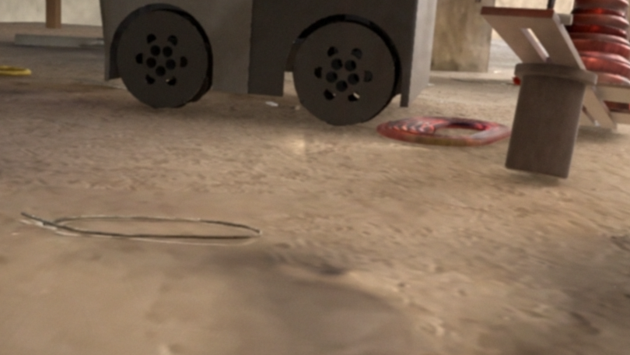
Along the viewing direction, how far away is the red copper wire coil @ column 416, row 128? ~141 cm
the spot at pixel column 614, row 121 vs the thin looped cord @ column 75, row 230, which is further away the spot at pixel column 614, row 121
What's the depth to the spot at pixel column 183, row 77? ~144 cm
